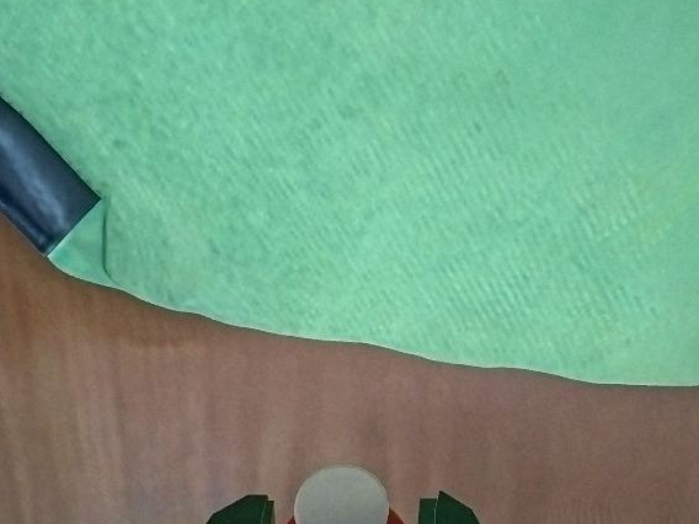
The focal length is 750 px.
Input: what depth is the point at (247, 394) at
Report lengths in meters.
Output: Approximately 0.221 m
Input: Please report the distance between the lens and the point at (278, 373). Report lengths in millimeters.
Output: Approximately 218 mm
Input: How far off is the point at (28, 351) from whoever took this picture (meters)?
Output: Approximately 0.215 m
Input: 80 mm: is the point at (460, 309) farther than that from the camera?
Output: Yes
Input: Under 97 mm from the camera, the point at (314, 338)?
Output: No
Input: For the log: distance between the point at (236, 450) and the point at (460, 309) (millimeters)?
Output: Approximately 80 mm
